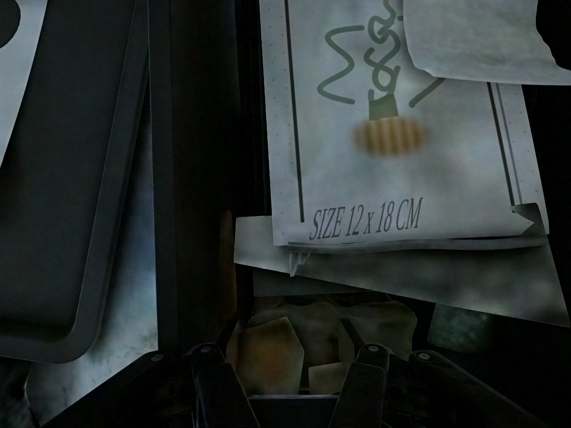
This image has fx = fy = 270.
depth from camera for the surface at 322,65
No need to be exact.
Answer: I'd say 0.15 m.
depth from camera for the surface at 416,174
No need to be exact.
Answer: I'd say 0.14 m.
depth from camera for the surface at 354,381
No need to be exact.
Answer: I'd say 0.08 m.
depth from camera for the surface at 106,163
No need to be exact.
Answer: I'd say 0.21 m.
depth from camera for the surface at 58,169
No need to be exact.
Answer: I'd say 0.22 m.
